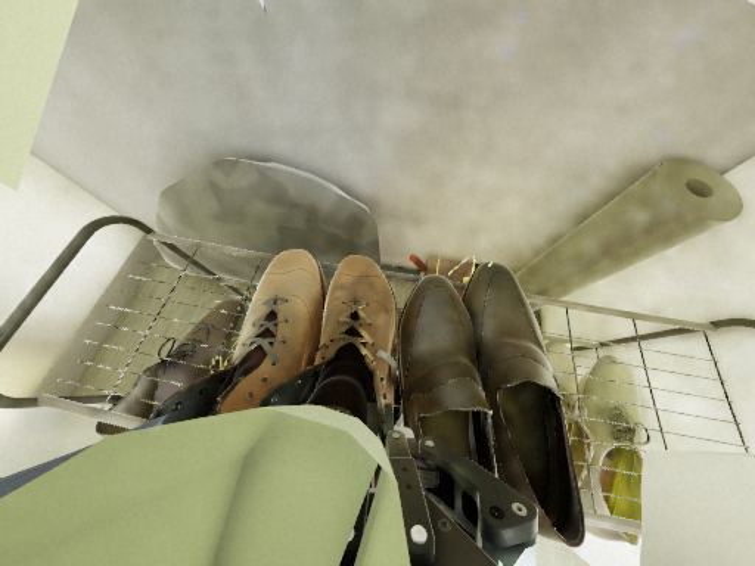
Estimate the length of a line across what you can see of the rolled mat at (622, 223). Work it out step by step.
Real size ≈ 12.8 cm
Endpoints: (612, 201), (639, 262)
Size in the image = √((639 - 612)² + (262 - 201)²) = 67 px
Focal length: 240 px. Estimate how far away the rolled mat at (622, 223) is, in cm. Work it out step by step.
Distance from the camera = focal length × real size / size in the image = 240 × 12.8 / 67 = 45.9 cm
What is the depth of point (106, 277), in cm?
83.2
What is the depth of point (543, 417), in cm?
29.5
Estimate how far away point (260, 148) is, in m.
0.50
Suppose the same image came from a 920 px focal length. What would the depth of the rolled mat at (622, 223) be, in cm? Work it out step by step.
Distance from the camera = focal length × real size / size in the image = 920 × 12.8 / 67 = 175.8 cm
